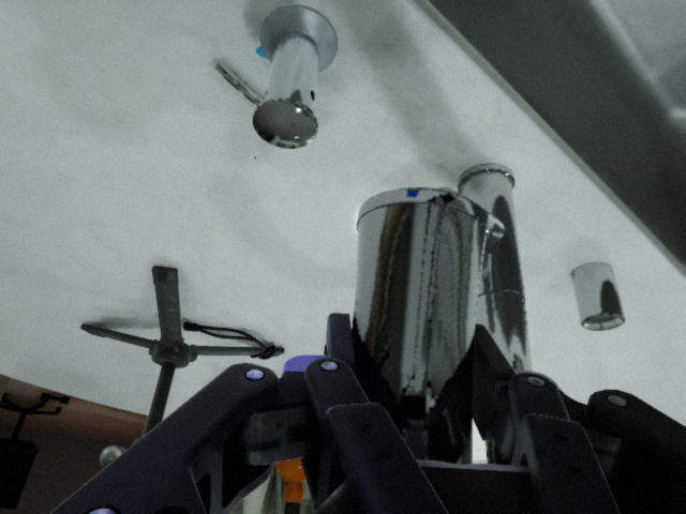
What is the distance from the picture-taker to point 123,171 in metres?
0.445

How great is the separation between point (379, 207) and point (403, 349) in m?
0.047

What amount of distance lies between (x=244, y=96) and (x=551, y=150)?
245mm

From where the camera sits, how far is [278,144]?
29.0 cm

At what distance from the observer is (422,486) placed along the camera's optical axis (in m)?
0.078

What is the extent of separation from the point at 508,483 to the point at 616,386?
936 mm

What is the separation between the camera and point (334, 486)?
98mm

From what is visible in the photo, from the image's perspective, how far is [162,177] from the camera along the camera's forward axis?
44.9 centimetres

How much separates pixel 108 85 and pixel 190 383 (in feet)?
2.621

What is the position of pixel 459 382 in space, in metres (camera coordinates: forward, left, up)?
(0.137, -0.033, -0.035)

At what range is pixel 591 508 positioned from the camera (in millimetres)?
77

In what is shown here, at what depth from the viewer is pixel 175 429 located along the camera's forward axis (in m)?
0.093

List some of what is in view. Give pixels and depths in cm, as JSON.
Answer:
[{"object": "thin metal rod", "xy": [219, 65], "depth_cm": 33.3}, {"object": "soap dispenser", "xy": [285, 121], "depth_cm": 27.2}, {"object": "black tripod stand", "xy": [176, 356], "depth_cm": 68.2}, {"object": "chrome air gap cap", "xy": [598, 281], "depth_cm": 51.6}]

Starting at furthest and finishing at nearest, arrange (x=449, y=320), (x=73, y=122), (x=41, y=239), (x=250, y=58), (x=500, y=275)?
(x=41, y=239)
(x=73, y=122)
(x=500, y=275)
(x=250, y=58)
(x=449, y=320)

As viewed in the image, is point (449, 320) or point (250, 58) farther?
point (250, 58)

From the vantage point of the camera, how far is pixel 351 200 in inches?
18.19

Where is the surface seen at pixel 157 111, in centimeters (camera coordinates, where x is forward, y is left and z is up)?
(38.0, 14.6, 11.4)

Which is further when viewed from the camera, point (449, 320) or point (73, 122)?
point (73, 122)
